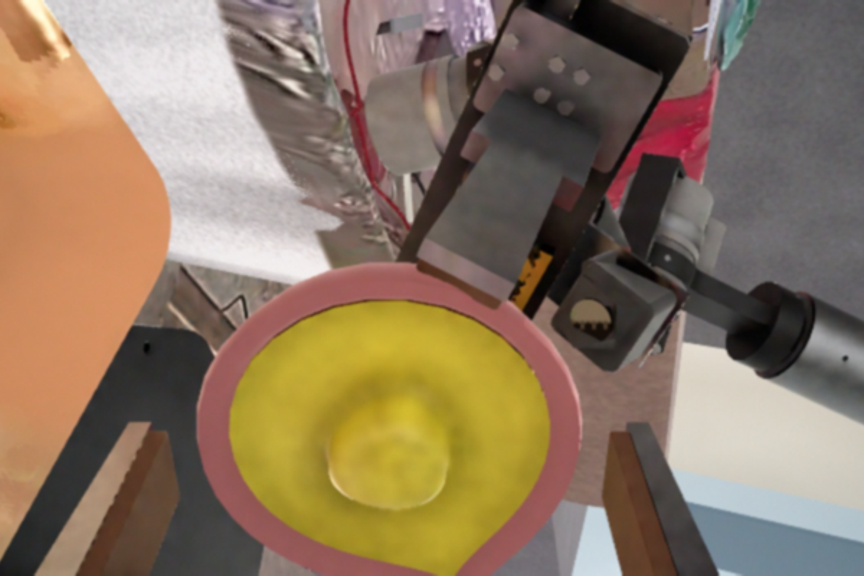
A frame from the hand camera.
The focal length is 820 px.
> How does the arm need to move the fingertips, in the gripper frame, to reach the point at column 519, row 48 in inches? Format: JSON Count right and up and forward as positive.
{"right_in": 1.1, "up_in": 2.1, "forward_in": 3.3}
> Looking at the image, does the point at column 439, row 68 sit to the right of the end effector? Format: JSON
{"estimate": true}
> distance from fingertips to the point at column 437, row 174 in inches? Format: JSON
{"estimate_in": 4.1}
